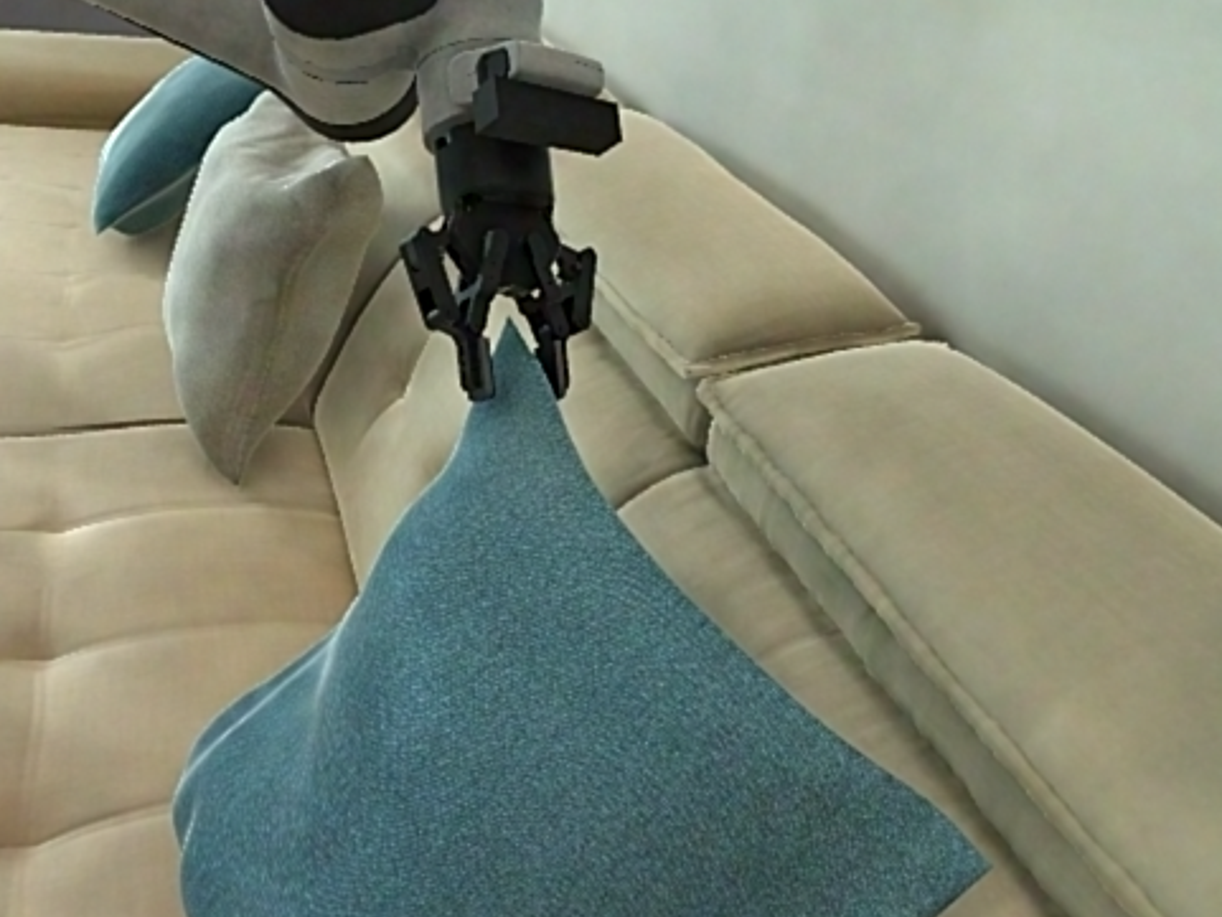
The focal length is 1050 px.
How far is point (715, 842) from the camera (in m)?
0.445
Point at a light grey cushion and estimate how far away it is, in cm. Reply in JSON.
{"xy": [295, 214], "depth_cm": 108.4}
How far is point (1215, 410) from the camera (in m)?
0.615
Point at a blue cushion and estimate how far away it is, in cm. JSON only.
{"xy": [491, 732], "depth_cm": 48.2}
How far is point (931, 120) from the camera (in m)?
0.821
